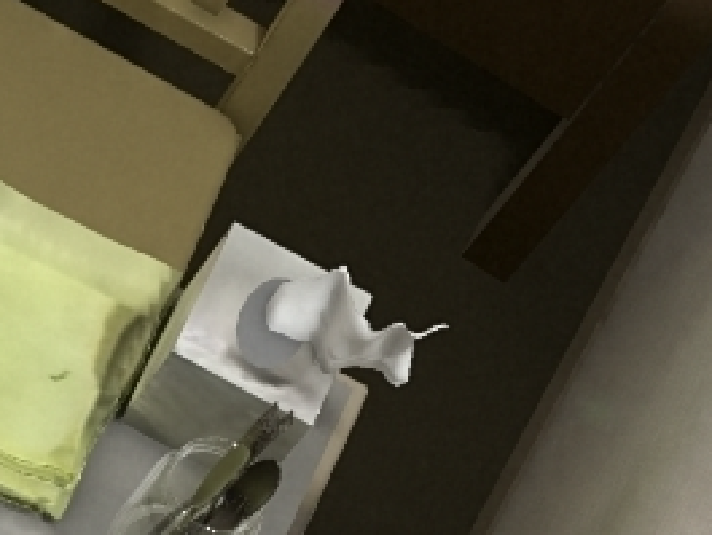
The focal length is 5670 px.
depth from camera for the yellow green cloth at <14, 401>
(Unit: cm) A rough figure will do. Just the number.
384
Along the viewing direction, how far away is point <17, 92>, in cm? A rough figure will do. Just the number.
431
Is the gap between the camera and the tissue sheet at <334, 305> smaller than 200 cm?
nope
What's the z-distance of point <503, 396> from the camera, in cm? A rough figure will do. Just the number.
486
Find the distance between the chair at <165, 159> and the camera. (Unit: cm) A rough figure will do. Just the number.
433
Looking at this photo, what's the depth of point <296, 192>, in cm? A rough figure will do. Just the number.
488
